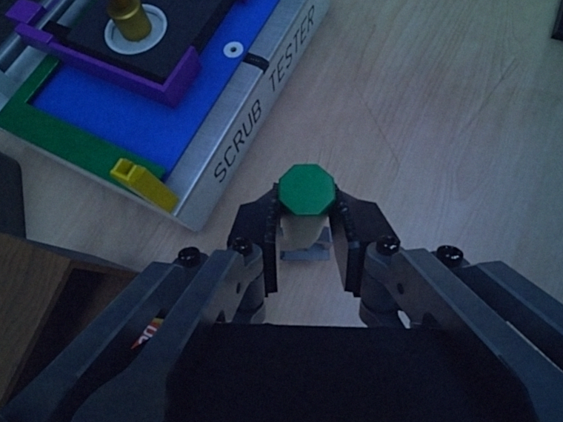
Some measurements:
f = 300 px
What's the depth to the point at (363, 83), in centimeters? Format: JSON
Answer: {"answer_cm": 28.3}
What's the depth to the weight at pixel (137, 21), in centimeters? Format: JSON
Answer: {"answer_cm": 20.2}
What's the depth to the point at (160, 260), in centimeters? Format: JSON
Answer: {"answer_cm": 24.1}
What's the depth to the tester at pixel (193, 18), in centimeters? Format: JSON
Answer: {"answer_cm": 21.4}
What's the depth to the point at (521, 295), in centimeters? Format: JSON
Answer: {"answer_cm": 5.1}
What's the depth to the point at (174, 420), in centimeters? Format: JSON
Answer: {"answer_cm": 3.8}
